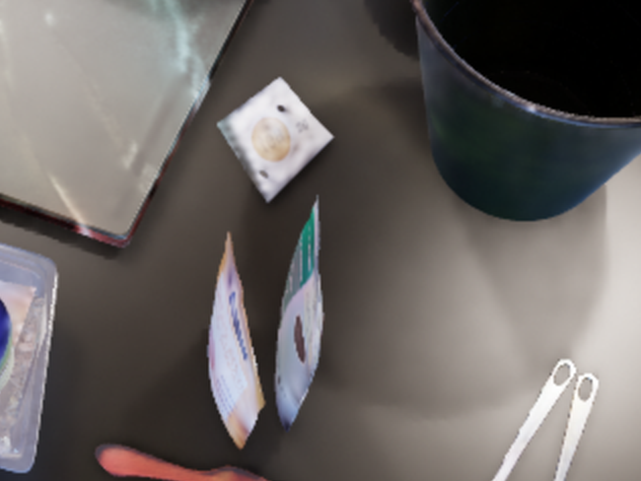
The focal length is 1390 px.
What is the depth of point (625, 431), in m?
1.179
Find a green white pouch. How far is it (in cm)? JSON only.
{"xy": [305, 358], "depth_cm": 106.1}
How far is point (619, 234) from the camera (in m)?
1.239
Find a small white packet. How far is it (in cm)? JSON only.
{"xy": [274, 143], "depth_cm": 126.5}
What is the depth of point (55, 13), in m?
1.287
